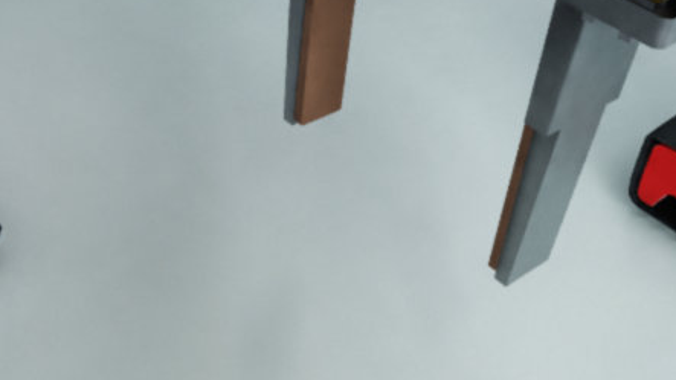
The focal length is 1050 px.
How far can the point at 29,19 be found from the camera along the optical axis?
1.307 ft

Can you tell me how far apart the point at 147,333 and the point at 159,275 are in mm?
21

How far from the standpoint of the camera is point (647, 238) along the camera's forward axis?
12.53 inches

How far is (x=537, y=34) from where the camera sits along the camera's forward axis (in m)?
0.397

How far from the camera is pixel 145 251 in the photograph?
12.25 inches

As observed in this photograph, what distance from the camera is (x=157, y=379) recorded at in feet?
0.911

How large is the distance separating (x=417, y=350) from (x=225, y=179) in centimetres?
8.9

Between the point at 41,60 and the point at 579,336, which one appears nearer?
the point at 579,336

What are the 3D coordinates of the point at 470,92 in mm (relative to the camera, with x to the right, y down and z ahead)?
(47, -35, 370)

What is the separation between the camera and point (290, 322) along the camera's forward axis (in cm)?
29.2

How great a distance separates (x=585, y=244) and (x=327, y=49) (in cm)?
10.3

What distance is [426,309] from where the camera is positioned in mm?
297

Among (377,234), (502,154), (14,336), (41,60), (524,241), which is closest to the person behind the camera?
(524,241)

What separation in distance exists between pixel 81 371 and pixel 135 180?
74 millimetres

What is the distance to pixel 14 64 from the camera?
14.84 inches

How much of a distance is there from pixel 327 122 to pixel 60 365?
0.124 m

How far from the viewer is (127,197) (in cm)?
32.8

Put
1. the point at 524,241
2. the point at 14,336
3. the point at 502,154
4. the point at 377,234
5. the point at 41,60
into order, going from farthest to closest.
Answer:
the point at 41,60 → the point at 502,154 → the point at 377,234 → the point at 14,336 → the point at 524,241

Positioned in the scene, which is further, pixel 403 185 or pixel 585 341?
pixel 403 185

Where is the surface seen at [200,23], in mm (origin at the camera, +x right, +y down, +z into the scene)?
(-52, -64, 398)

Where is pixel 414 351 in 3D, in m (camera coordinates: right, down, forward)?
(0.021, 0.044, 0.285)

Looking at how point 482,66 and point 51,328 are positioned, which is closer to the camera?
point 51,328

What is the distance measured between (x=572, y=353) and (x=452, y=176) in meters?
0.076
